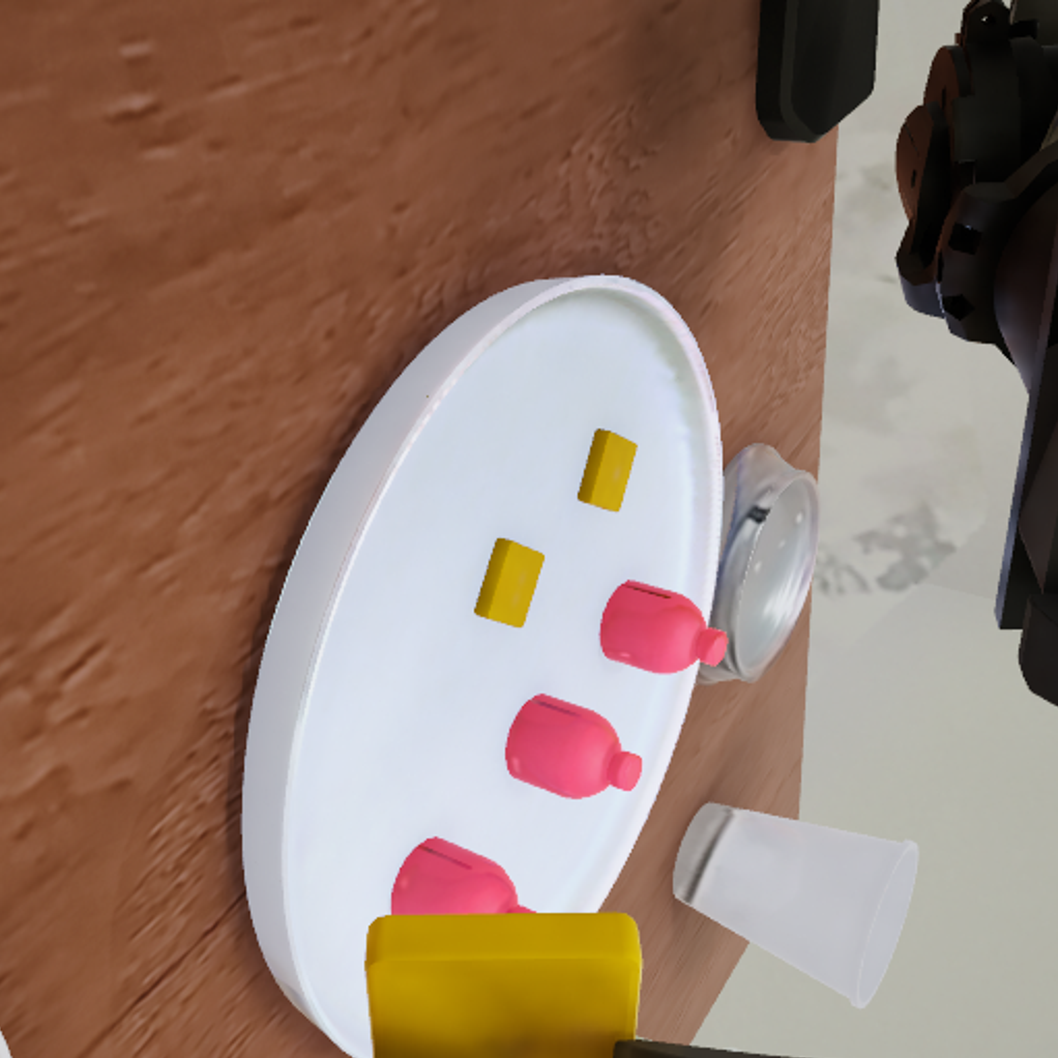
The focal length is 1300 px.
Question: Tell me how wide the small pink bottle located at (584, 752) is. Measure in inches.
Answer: Approximately 1.1in.

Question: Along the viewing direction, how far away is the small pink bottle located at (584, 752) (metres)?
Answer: Approximately 0.383m.

